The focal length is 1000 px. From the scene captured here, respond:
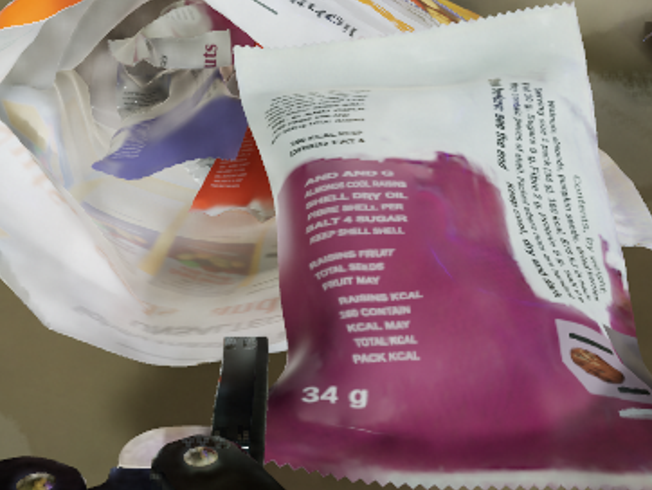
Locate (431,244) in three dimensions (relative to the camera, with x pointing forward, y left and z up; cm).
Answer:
(16.6, -1.7, 0.0)

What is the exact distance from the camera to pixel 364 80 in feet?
0.712

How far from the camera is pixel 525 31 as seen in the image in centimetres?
21.9

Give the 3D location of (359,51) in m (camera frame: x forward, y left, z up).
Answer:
(0.221, -0.007, 0.043)

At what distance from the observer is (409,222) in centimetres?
16.9

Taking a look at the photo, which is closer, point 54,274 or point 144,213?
point 54,274

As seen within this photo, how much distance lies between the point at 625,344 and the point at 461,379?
0.035 m

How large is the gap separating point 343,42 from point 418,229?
0.070 meters

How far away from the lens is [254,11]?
0.891 ft

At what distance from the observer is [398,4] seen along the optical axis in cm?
35.6

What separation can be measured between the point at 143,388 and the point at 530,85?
0.428 metres

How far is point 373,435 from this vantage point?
0.148 metres

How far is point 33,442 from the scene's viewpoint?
0.603 meters

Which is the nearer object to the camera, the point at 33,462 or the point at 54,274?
the point at 33,462

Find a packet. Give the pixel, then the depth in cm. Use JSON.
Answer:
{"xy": [197, 99], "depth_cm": 46.3}

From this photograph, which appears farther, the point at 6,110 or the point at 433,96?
the point at 6,110

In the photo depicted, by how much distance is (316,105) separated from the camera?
7.80 inches
